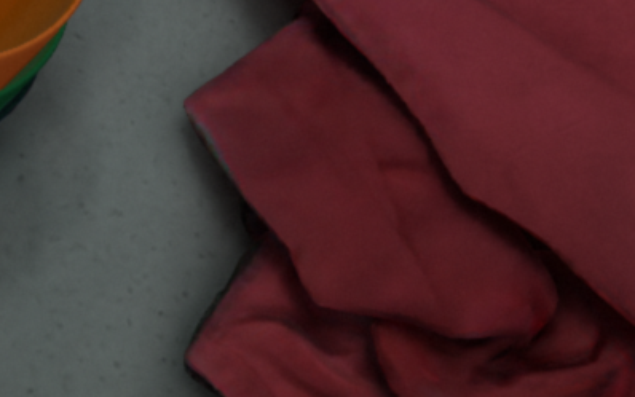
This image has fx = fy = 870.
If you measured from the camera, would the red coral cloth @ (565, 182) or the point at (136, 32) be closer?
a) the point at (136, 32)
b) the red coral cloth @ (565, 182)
b) the red coral cloth @ (565, 182)
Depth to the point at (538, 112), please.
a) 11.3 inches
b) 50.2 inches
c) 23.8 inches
a) 11.3 inches
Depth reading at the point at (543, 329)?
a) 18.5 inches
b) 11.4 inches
b) 11.4 inches
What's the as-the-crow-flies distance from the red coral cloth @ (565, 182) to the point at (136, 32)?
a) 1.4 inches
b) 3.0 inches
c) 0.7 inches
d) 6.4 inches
d) 6.4 inches
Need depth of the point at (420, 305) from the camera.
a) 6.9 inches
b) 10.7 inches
b) 10.7 inches
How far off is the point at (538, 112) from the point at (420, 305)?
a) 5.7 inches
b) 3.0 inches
b) 3.0 inches
